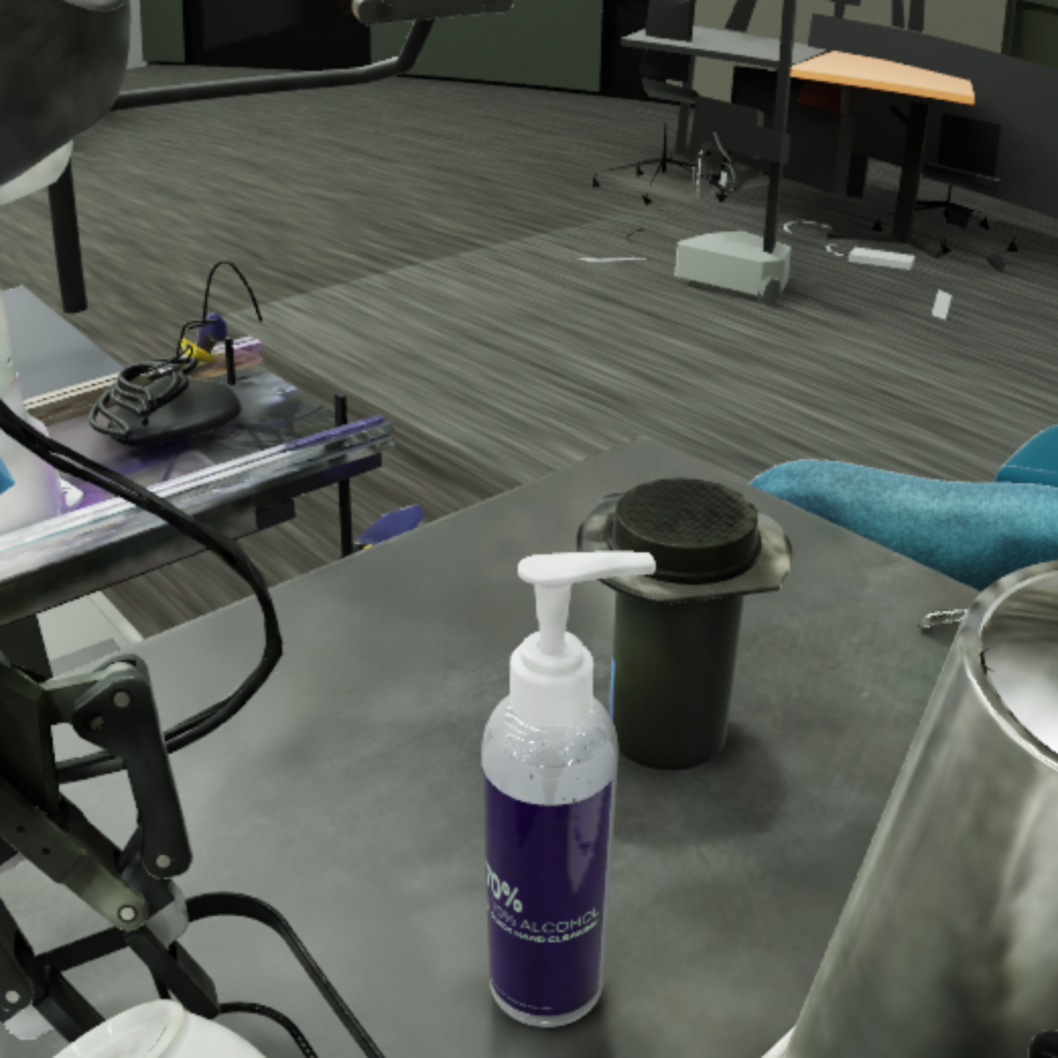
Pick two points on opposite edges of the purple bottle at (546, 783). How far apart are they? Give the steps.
Actual size ≈ 4.6 cm
Edges: (481, 775), (615, 792)
Size in pixels = √((615 − 481)² + (792 − 775)²) = 135 px
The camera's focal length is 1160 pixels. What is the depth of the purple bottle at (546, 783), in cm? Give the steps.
Depth = focal length × actual size / size in pixels = 1160 × 4.6 / 135 = 39.5 cm
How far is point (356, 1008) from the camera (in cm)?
43.9
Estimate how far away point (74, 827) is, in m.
0.29
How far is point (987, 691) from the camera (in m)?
0.27
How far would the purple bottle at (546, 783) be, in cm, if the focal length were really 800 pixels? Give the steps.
Depth = focal length × actual size / size in pixels = 800 × 4.6 / 135 = 27.3 cm
